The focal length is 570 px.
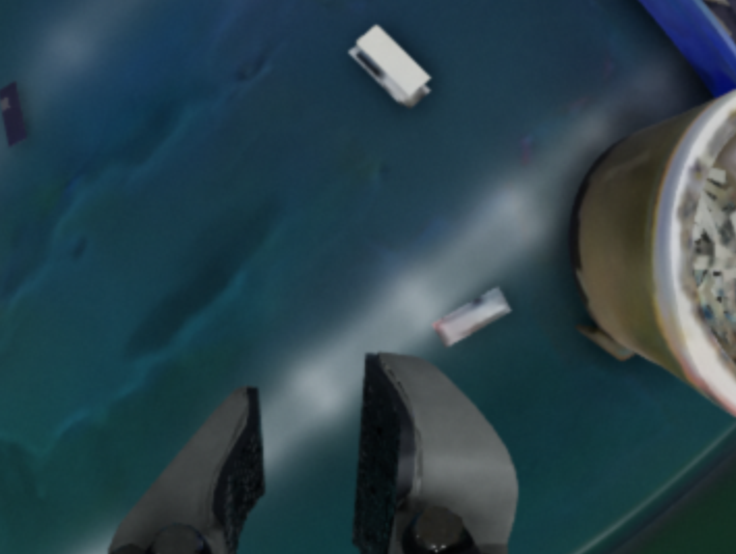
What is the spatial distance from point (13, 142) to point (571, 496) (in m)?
0.33

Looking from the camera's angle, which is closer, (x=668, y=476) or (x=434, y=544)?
(x=434, y=544)

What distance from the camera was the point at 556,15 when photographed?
23.3 centimetres

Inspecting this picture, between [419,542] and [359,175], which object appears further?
[359,175]

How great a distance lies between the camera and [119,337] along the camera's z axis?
0.26 meters

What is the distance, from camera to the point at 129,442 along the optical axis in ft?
0.85

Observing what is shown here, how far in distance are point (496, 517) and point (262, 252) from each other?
184 millimetres

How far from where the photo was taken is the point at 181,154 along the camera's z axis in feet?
0.81

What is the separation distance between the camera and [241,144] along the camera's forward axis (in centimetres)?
24.5

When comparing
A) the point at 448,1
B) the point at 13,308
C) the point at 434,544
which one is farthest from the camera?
the point at 13,308

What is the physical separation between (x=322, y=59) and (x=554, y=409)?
0.618ft

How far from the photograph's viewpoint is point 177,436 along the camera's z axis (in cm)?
25.9

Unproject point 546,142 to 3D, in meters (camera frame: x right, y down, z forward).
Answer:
(0.078, -0.060, 0.239)

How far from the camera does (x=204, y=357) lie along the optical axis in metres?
0.26

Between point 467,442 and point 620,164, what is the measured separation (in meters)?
0.15

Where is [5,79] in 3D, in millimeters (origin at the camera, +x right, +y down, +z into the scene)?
(-186, -111, 247)

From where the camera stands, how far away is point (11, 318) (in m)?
0.26
